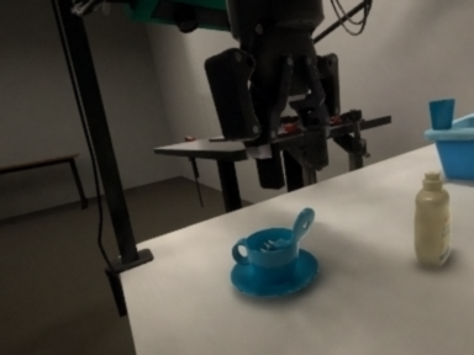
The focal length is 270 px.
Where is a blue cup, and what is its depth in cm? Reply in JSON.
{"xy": [272, 274], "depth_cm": 27.5}
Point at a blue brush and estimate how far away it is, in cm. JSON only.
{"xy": [301, 217], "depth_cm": 24.2}
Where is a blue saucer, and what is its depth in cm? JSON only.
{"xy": [238, 274], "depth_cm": 31.4}
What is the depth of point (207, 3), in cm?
24.3
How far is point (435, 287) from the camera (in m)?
0.251
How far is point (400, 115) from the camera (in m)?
1.236
